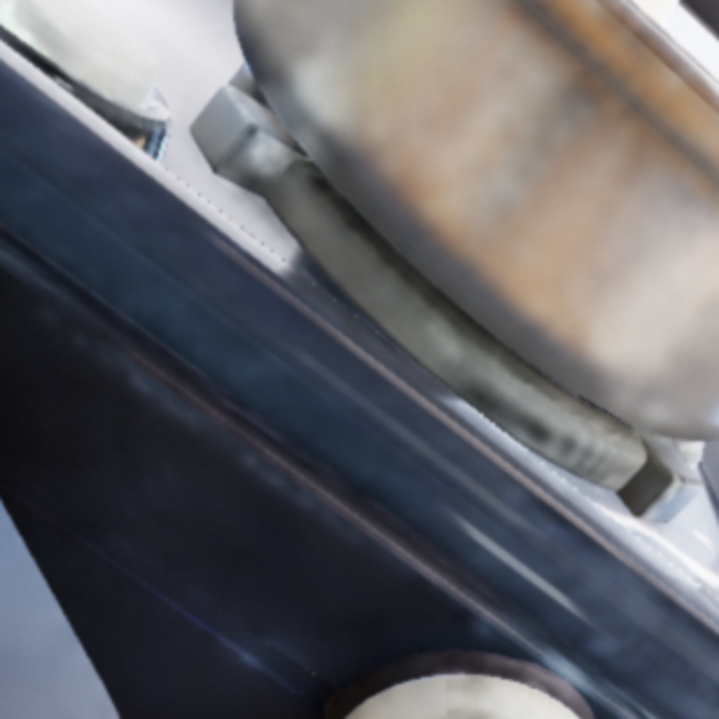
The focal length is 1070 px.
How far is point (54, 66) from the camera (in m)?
0.095
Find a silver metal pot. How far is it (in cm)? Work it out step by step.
Location: (577, 115)
Opposite edges: (443, 293), (679, 42)
Size in the image = √((679 − 443)² + (293 − 42)²) = 345 px
Physical size ≈ 3.2 cm
Distance = focal length × physical size ÷ size in the image = 1070 × 3.2 ÷ 345 = 9.9 cm
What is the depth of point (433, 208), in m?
0.104
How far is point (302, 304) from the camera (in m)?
0.095
